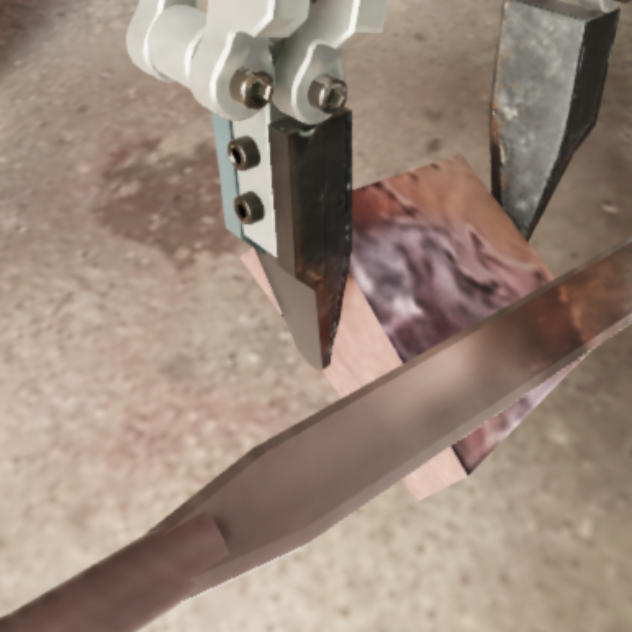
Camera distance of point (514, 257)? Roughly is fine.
7 in
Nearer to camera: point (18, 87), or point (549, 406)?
Point (549, 406)
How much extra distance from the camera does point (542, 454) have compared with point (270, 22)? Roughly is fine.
8 in
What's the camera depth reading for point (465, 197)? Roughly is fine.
7 in
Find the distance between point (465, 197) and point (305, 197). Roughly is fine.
3 in
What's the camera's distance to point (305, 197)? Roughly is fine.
4 in
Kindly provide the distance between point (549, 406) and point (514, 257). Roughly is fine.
6 in
